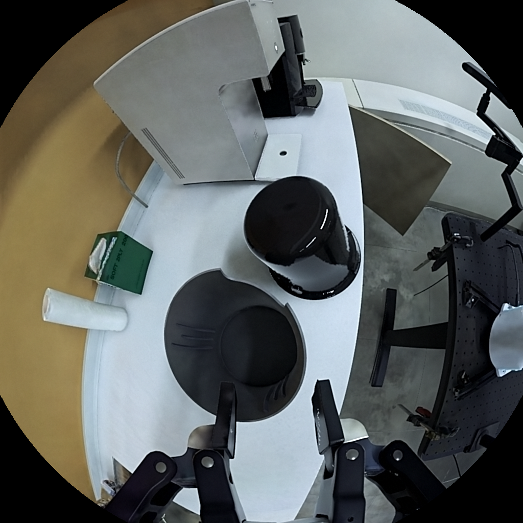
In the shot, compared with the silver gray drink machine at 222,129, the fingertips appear lower.
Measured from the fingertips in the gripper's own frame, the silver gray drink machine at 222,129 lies 7.9 centimetres to the left, 20.0 centimetres up and 31.7 centimetres forward.
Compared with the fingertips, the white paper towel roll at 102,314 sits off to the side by 35.6 centimetres to the left.
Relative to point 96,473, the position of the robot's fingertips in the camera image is higher.
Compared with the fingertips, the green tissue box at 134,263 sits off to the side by 30.0 centimetres to the left.
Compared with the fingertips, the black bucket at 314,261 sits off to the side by 5.6 centimetres to the right.
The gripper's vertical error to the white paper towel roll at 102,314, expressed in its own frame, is 13.8 centimetres down.
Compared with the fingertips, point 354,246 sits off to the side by 15.4 centimetres to the right.
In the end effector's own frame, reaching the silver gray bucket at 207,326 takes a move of 9.1 centimetres to the left, 10.7 centimetres down and 17.2 centimetres forward.
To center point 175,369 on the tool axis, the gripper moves 11.6 centimetres to the left and 11.0 centimetres down.
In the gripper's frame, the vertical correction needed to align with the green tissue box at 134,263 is 6.0 centimetres down.
